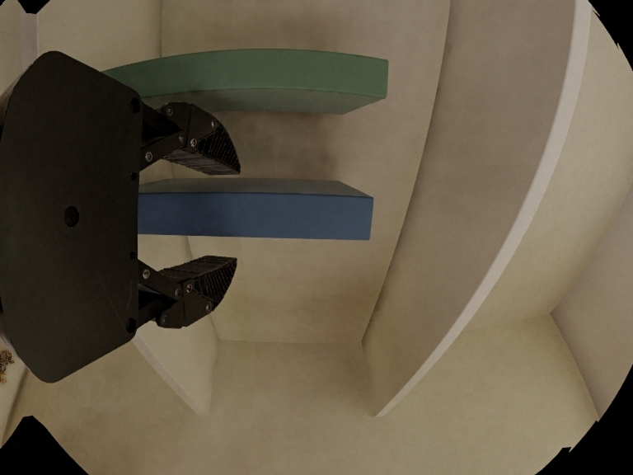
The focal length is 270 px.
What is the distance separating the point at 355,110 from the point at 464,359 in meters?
0.660

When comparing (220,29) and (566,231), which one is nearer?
(220,29)

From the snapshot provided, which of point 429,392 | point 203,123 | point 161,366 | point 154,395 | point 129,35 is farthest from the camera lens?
point 429,392

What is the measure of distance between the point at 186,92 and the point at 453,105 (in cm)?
27.6

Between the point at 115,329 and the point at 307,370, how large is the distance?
0.575 m

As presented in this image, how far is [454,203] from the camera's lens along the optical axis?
0.274m

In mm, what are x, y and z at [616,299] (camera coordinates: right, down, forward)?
(898, 186, 430)

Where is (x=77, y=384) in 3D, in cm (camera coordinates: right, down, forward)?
(-59.5, 36.5, 41.0)

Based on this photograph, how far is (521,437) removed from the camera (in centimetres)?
40.0

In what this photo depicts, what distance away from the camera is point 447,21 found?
23.2cm

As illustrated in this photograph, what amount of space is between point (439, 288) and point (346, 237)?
172 mm

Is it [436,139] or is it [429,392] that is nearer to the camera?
[436,139]

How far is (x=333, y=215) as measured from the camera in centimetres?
19.7

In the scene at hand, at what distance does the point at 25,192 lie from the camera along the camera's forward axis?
1.28 inches

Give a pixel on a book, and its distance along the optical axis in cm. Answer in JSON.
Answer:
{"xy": [220, 206], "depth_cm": 18.8}

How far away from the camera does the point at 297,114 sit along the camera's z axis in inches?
12.13

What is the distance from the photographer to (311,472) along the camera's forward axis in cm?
38.4

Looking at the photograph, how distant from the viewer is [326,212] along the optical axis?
19.6 cm
